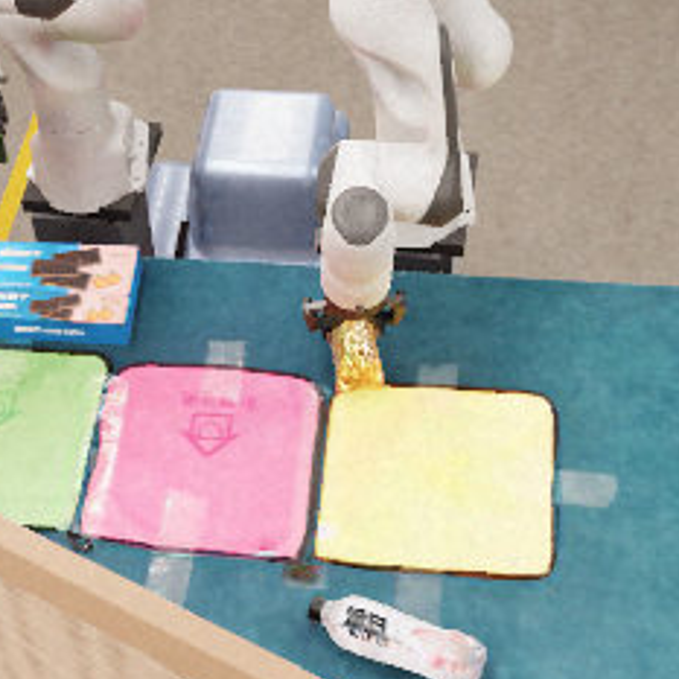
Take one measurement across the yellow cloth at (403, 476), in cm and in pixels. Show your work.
Physical size ~ 28.9 cm
Edge pixels: (323, 471), (550, 486)
Size in pixels = sqrt((550 - 323)**2 + (486 - 471)**2) = 227 px
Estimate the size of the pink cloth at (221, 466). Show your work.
Physical size ~ 28.7 cm
Edge pixels: (90, 456), (308, 473)
Size in pixels = sqrt((308 - 90)**2 + (473 - 456)**2) = 219 px
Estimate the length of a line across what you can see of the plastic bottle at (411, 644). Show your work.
Physical size ~ 19.6 cm
Edge pixels: (320, 612), (480, 669)
Size in pixels = sqrt((480 - 320)**2 + (669 - 612)**2) = 170 px
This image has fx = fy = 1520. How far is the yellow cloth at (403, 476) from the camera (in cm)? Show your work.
Depth = focal length * physical size / size in pixels = 1520 * 28.9 / 227 = 193.5 cm
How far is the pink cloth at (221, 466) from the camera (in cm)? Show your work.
Depth = focal length * physical size / size in pixels = 1520 * 28.7 / 219 = 199.2 cm
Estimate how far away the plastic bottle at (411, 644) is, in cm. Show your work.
Depth = focal length * physical size / size in pixels = 1520 * 19.6 / 170 = 175.2 cm
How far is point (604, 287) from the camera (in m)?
2.149
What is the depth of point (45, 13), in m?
1.718
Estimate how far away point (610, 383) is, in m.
2.034
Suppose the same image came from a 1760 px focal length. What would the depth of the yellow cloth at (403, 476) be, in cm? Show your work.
Depth = focal length * physical size / size in pixels = 1760 * 28.9 / 227 = 224.1 cm
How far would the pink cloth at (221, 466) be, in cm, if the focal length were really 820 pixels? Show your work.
Depth = focal length * physical size / size in pixels = 820 * 28.7 / 219 = 107.5 cm
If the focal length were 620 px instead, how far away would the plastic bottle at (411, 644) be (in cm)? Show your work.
Depth = focal length * physical size / size in pixels = 620 * 19.6 / 170 = 71.5 cm
